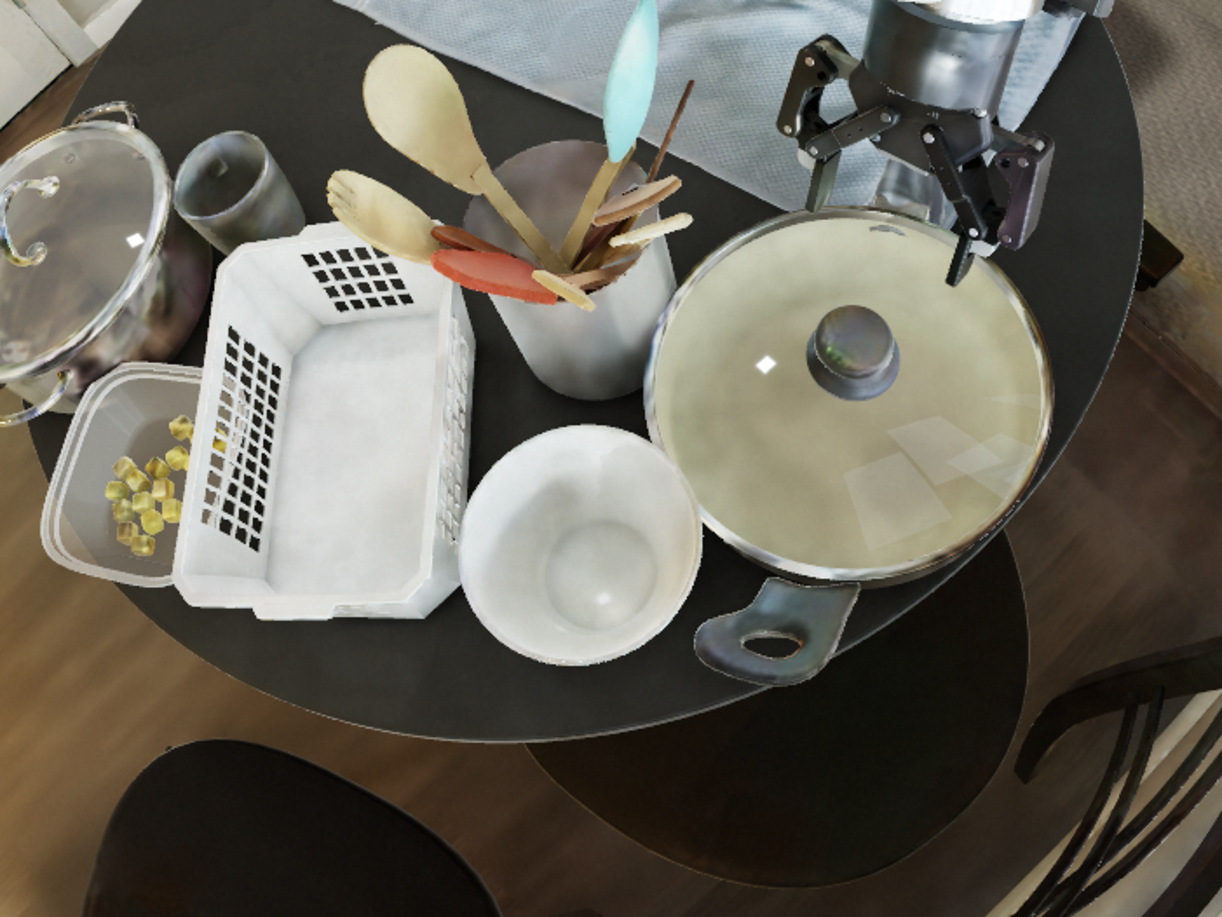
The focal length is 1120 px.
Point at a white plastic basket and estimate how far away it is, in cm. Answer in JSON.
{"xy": [330, 480], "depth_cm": 85.8}
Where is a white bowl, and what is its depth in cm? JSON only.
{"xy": [562, 518], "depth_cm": 78.4}
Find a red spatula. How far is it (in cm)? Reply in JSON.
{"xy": [480, 274], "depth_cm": 63.9}
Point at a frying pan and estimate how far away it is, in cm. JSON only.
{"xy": [778, 598], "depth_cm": 68.7}
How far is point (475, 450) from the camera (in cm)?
84.3
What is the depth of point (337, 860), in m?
1.069
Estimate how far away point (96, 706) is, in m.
1.718
